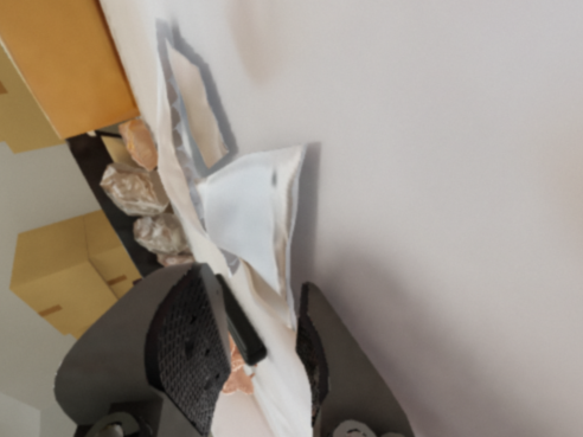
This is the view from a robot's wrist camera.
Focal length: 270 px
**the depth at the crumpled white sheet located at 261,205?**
~0.092 m.

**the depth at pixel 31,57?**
~0.311 m.

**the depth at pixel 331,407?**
~0.056 m.

